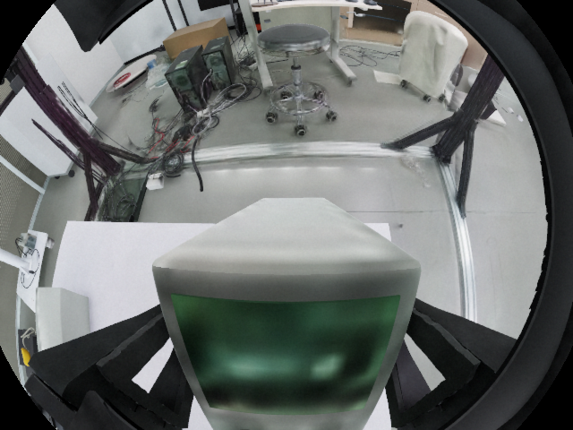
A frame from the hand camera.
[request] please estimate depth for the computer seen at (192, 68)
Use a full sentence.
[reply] The depth at the computer seen at (192, 68) is 1.127 metres.
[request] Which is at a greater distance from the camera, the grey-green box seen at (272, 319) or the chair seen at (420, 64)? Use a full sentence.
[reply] In this photo, of the grey-green box seen at (272, 319) and the chair seen at (420, 64), the more distant one is the chair.
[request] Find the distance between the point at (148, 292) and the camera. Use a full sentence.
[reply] From the viewpoint of this photo, the point at (148, 292) is 0.307 metres away.
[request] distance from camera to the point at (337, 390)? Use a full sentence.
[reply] Looking through the camera, the point at (337, 390) is about 0.059 metres away.
